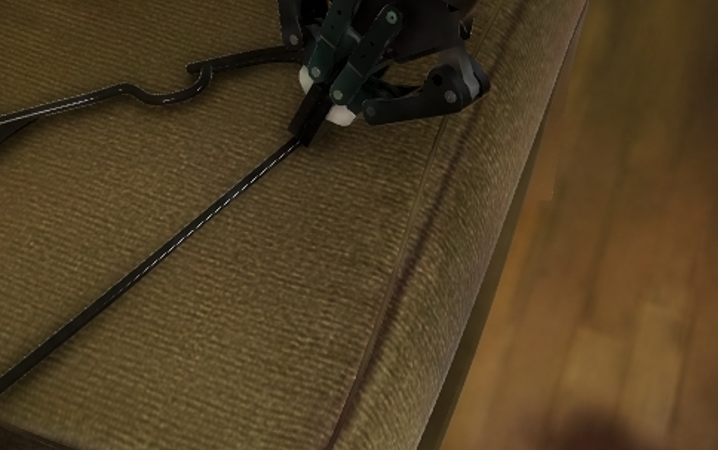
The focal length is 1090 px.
Depth-wise, how much farther is the spot at pixel (562, 198) than the spot at pixel (74, 152)? Use mm.
Close to 605 millimeters.
Say the depth of the spot at pixel (399, 128). Use mm.
The spot at pixel (399, 128) sits about 584 millimeters away.
Find which of the spot at pixel (49, 48) and the spot at pixel (172, 294) lies farther from the camera.
It's the spot at pixel (49, 48).
